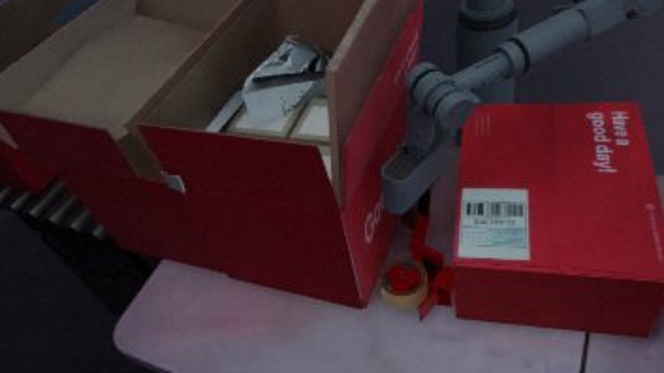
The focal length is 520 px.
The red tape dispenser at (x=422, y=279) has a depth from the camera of 98 cm.
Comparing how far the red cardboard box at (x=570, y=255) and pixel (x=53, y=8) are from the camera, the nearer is the red cardboard box at (x=570, y=255).
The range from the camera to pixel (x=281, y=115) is 98 cm.
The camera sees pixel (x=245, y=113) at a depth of 101 cm.
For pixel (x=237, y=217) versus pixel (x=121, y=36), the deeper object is pixel (x=121, y=36).
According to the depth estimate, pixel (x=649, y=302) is 80 cm from the camera.
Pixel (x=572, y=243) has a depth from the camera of 82 cm.
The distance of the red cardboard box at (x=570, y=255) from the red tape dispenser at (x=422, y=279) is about 27 cm.
